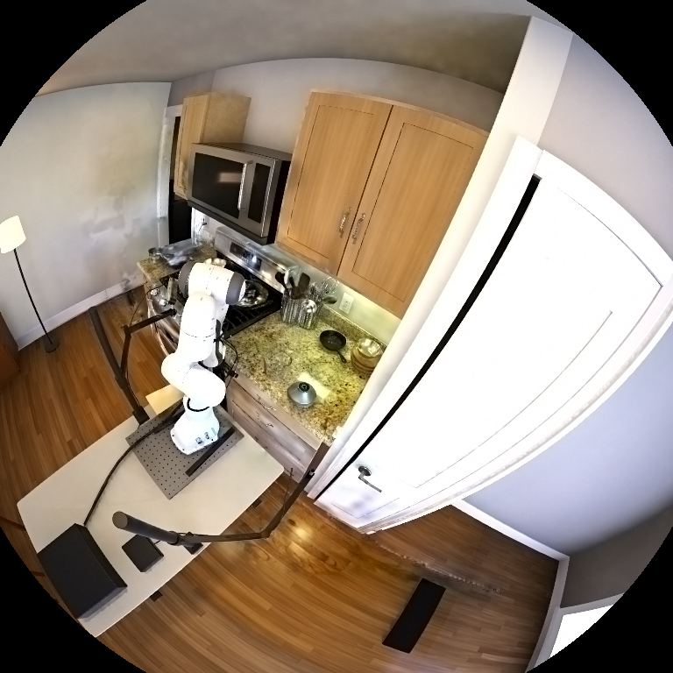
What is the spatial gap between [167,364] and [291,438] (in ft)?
2.60

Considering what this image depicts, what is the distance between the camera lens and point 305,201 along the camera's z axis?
1.02 meters

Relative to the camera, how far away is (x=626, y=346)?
0.34 meters

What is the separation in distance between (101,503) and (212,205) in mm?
1527

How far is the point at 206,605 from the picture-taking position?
867 millimetres

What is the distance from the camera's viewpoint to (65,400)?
1415 mm

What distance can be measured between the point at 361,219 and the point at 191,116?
142.9 centimetres

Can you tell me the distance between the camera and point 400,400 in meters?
1.65

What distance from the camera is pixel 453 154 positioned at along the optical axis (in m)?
0.64

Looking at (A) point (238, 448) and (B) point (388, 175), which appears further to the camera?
(A) point (238, 448)

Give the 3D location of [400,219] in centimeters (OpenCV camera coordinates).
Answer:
(22.1, -40.8, 84.9)

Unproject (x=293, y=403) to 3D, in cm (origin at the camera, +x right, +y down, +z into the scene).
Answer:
(-19.3, 29.9, 115.0)

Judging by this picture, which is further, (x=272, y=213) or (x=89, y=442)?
(x=89, y=442)

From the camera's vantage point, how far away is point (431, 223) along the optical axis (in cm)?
79.6

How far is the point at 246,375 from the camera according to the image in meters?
1.23

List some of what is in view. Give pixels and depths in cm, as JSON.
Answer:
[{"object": "steel utensil holder", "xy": [289, 318], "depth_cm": 154.0}, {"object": "drawer", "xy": [292, 449], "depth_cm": 139.1}, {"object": "small black frying pan", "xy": [330, 341], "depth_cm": 155.2}, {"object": "clear food processor bowl", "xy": [275, 361], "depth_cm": 131.4}]

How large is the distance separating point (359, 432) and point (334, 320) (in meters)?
0.81

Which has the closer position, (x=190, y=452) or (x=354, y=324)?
(x=190, y=452)
